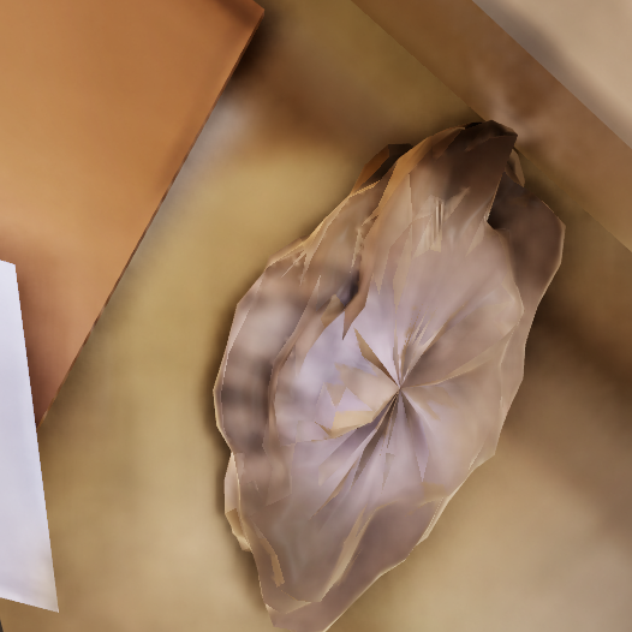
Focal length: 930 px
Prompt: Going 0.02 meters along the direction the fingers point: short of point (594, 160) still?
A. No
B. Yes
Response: B

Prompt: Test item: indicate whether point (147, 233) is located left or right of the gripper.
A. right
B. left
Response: B

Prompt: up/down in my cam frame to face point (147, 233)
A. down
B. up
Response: B

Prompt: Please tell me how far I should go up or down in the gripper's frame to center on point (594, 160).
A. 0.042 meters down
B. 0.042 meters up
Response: B

